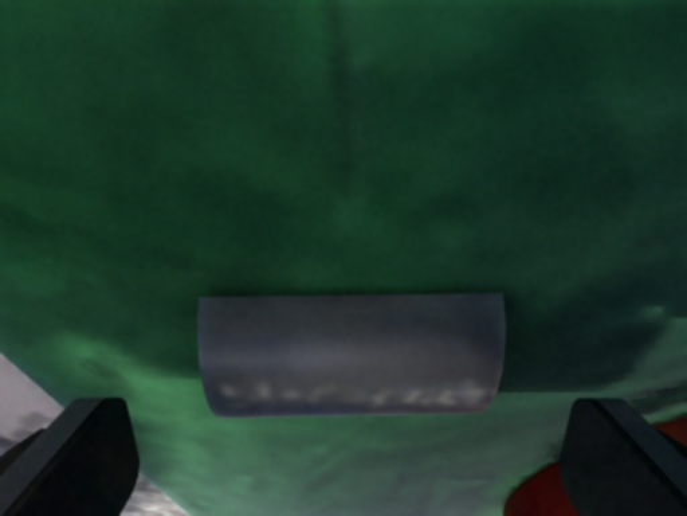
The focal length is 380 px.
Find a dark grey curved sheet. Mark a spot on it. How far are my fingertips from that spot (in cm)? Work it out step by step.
Where the fingertips would meet: at (348, 412), depth ≈ 8.1 cm
Dark grey curved sheet: at (285, 375), depth ≈ 8.5 cm
Forward = object depth - fingertip depth = 8.5 - 8.1 = 0.4 cm
Right of the fingertips ≈ -1.4 cm
Down from the fingertips ≈ -0.7 cm
Distance = √(forward² + right² + down²) = √(0.4² + (-1.4)² + (-0.7)²) = 1.6 cm
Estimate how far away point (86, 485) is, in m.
0.06
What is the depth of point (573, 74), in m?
0.06
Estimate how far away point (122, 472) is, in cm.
7.2
